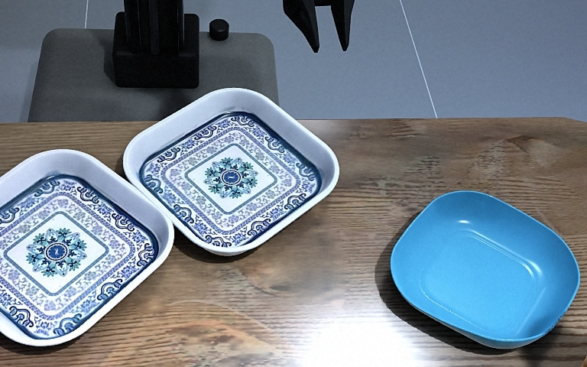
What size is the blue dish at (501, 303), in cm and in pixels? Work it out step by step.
Actual size ≈ 13.3 cm
Opposite edges: (408, 225), (563, 314)
Size in the image = √((563 − 408)² + (314 − 225)²) = 179 px
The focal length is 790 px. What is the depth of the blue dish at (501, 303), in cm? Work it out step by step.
Distance = focal length × actual size / size in the image = 790 × 13.3 / 179 = 58.7 cm
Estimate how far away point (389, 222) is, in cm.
65.7
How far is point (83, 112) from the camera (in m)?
1.442
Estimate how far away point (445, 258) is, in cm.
63.3
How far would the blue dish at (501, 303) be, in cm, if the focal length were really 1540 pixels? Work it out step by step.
Distance = focal length × actual size / size in the image = 1540 × 13.3 / 179 = 114.4 cm
